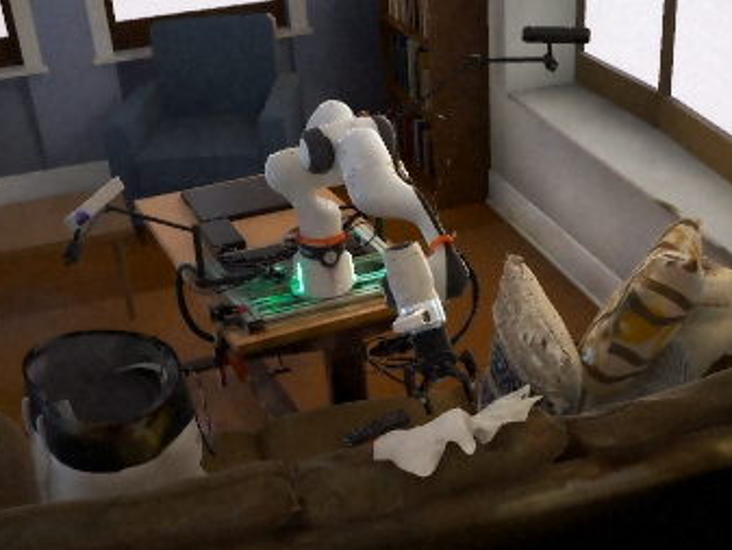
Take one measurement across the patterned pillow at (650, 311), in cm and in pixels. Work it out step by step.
True size ≈ 17.2 cm
Endpoints: (619, 285), (675, 332)
Size in pixels = sqrt((675 - 619)^2 + (332 - 285)^2) = 73 px
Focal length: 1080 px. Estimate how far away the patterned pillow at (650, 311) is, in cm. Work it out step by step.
Depth = focal length * true size / size in pixels = 1080 * 17.2 / 73 = 254.5 cm
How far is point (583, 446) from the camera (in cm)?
214.7
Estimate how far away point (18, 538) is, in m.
1.863
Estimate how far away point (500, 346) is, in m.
2.526
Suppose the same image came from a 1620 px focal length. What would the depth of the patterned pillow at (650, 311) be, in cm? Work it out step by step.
Depth = focal length * true size / size in pixels = 1620 * 17.2 / 73 = 381.7 cm
